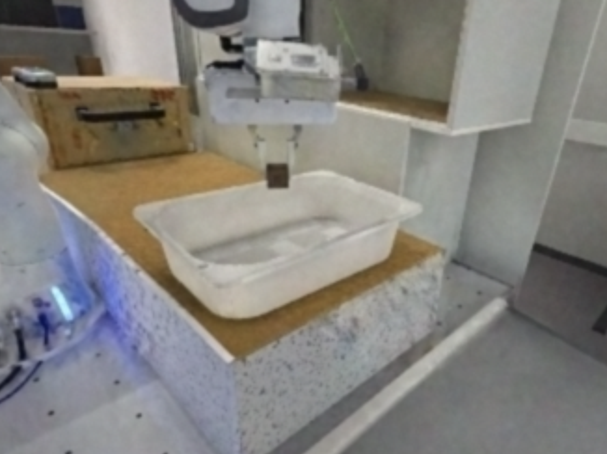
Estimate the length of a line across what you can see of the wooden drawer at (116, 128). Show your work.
True span: about 19.5 cm
Edges: (112, 89), (120, 158)
Span in the image = sqrt((120 - 112)^2 + (158 - 89)^2) = 69 px
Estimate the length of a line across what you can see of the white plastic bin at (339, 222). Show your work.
True span: about 36.0 cm
Edges: (169, 265), (398, 222)
Span in the image = sqrt((398 - 169)^2 + (265 - 222)^2) = 233 px
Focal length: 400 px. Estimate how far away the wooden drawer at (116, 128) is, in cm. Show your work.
Depth = focal length * true span / span in the image = 400 * 19.5 / 69 = 113.0 cm
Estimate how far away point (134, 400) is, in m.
0.667
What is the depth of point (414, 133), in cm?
84.3
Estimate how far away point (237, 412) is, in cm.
52.1
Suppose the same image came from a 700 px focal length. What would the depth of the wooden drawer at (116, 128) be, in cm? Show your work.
Depth = focal length * true span / span in the image = 700 * 19.5 / 69 = 197.8 cm
